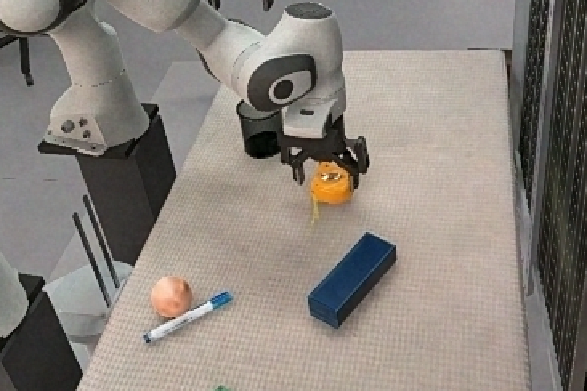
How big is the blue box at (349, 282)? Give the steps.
True size ≈ 16.0 cm
Opposite edges: (317, 318), (387, 241)
Size in pixels = √((387 - 317)² + (318 - 241)²) = 104 px
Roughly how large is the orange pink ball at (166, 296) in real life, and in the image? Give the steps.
True size ≈ 6.1 cm
Opposite edges: (150, 296), (192, 296)
Size in pixels = 192 - 150 = 42 px
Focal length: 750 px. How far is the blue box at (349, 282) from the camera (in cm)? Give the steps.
Distance from the camera = focal length × true size / size in pixels = 750 × 16.0 / 104 = 115.4 cm
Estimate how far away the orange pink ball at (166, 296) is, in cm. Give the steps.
Distance from the camera = focal length × true size / size in pixels = 750 × 6.1 / 42 = 108.9 cm
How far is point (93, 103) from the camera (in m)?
1.47
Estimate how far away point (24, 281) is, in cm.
123.2
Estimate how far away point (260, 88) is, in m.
1.06
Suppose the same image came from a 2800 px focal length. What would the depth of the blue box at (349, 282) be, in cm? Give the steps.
Distance from the camera = focal length × true size / size in pixels = 2800 × 16.0 / 104 = 430.8 cm
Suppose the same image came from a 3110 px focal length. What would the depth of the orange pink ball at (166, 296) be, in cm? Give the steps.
Distance from the camera = focal length × true size / size in pixels = 3110 × 6.1 / 42 = 451.7 cm
